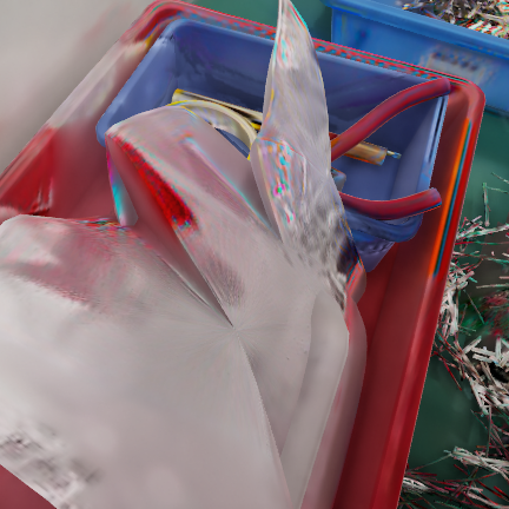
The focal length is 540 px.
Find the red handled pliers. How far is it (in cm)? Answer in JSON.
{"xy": [400, 101], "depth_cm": 34.8}
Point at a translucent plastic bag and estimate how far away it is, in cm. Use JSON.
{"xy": [182, 368], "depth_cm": 20.7}
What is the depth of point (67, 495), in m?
0.177
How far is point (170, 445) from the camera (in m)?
0.180
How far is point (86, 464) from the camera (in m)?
0.182
